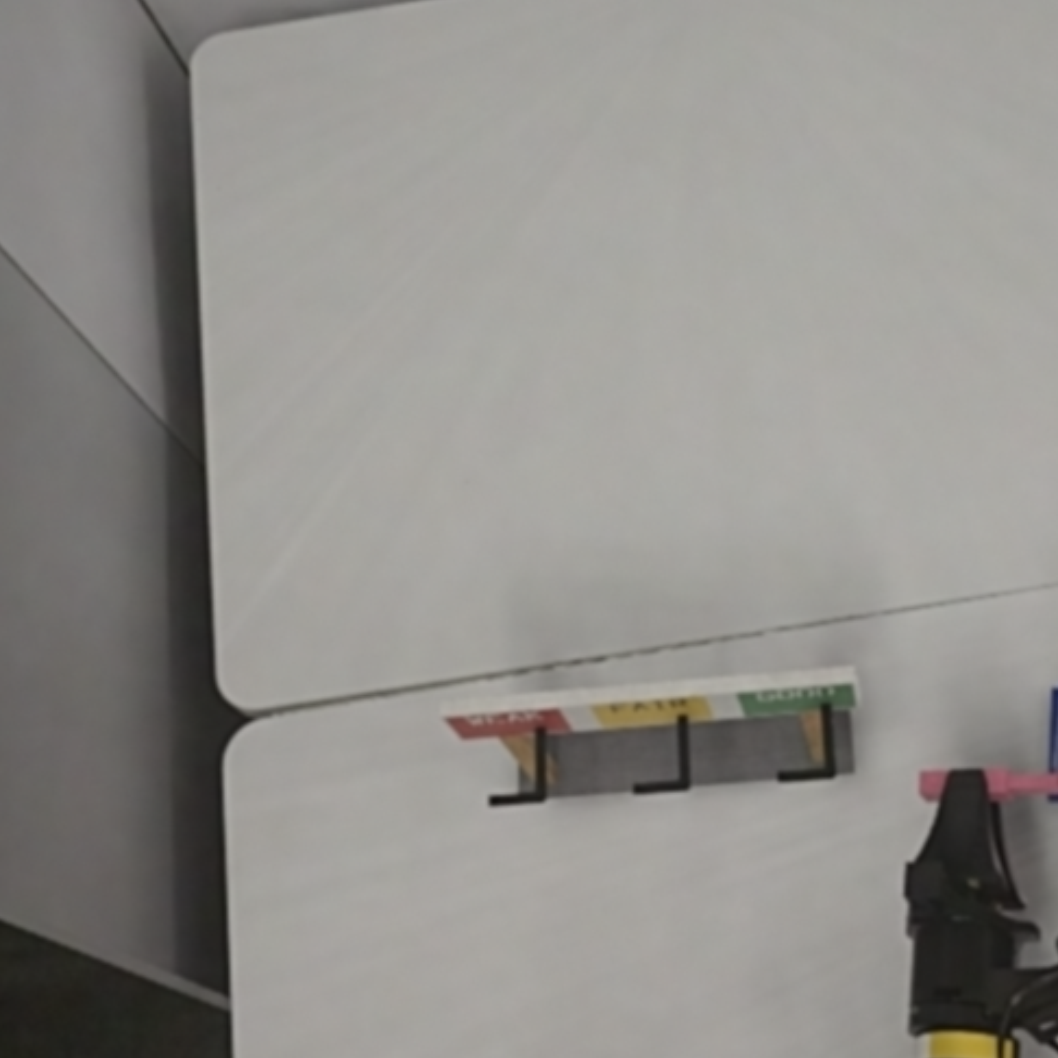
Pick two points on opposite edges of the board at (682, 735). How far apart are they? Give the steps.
Actual span ≈ 22.9 cm
Endpoints: (507, 750), (850, 721)
Span in the image = √((850 − 507)² + (750 − 721)²) = 344 px
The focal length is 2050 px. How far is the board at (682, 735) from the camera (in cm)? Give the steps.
Distance from the camera = focal length × actual span / span in the image = 2050 × 22.9 / 344 = 136.5 cm
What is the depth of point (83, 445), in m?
1.356
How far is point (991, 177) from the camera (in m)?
1.527
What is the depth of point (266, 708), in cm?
139.9
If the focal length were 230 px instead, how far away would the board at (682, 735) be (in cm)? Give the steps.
Distance from the camera = focal length × actual span / span in the image = 230 × 22.9 / 344 = 15.3 cm
